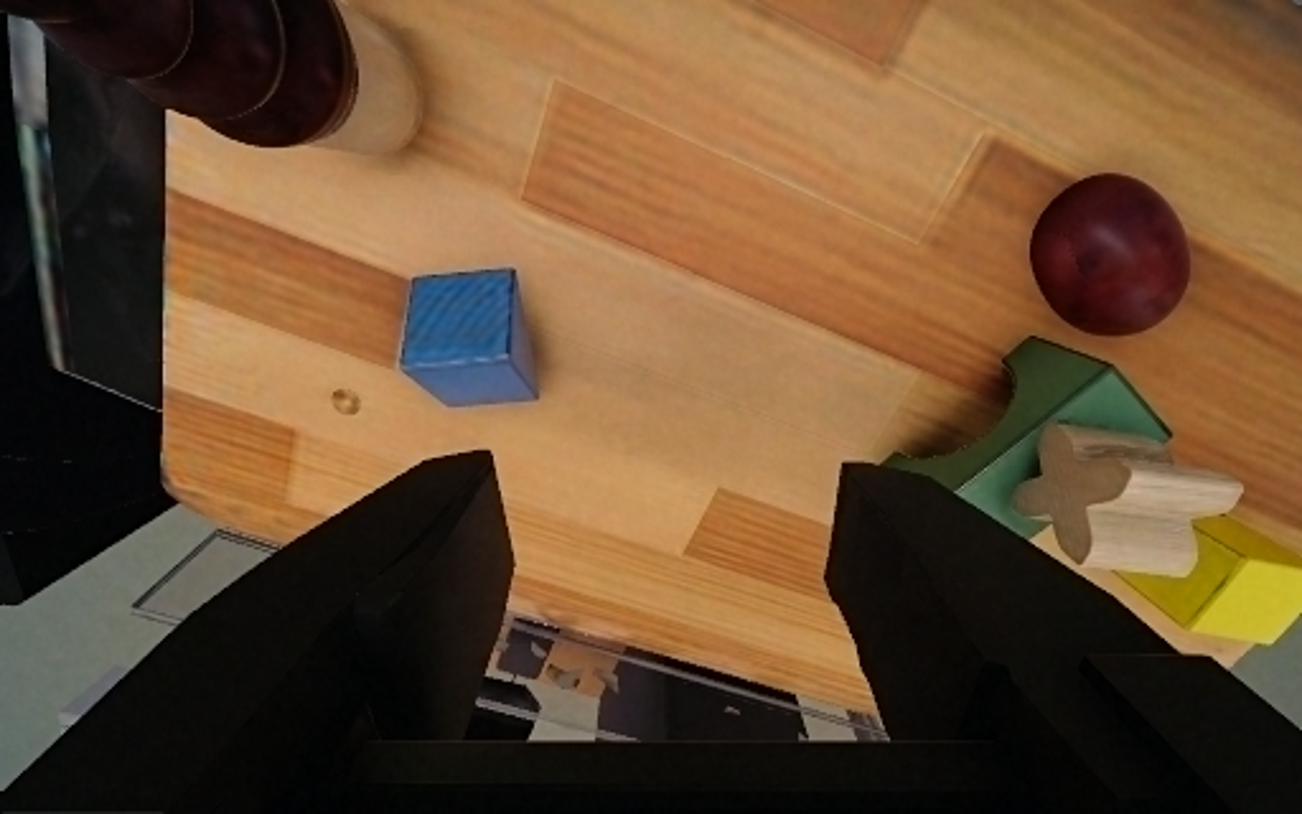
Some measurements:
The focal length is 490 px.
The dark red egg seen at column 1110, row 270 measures 4.2 centimetres across.
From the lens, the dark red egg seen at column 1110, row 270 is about 12.2 centimetres away.
